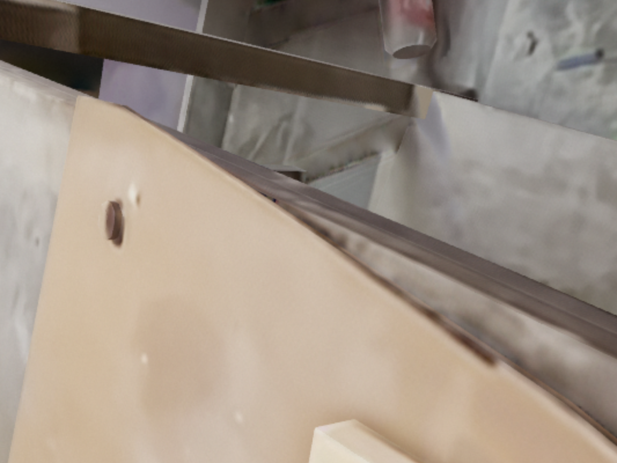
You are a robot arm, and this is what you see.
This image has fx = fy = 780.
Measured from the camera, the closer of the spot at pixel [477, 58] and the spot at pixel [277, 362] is the spot at pixel [277, 362].
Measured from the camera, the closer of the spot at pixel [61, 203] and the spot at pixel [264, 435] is the spot at pixel [264, 435].
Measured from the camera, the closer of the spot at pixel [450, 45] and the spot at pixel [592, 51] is the spot at pixel [592, 51].
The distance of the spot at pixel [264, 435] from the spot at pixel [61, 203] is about nineteen centimetres.
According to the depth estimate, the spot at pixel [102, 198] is thirty-seven centimetres from the camera.
